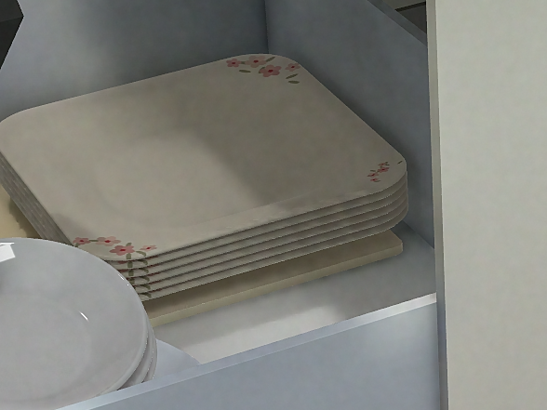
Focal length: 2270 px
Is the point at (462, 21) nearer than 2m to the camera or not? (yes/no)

Yes.

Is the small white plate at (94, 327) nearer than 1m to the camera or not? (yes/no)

No.

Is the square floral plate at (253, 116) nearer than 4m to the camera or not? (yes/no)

Yes.

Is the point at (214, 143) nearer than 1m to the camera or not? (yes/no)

No.

